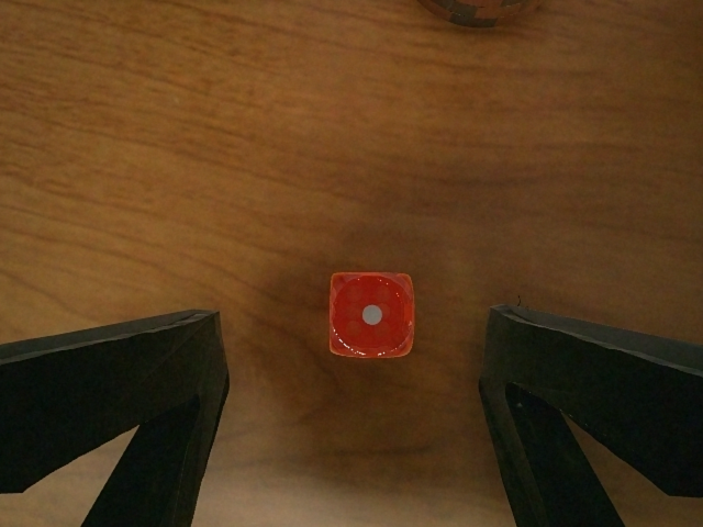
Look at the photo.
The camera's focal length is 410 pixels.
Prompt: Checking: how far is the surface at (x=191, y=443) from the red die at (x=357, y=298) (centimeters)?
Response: 3.5 cm

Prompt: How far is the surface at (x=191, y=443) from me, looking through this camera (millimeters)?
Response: 61 mm

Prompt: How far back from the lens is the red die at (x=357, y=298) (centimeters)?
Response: 7.5 cm

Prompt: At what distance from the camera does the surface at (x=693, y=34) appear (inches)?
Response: 3.8 in

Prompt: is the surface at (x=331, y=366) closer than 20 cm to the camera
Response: yes

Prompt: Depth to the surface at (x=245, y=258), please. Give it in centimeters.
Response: 9.1 cm

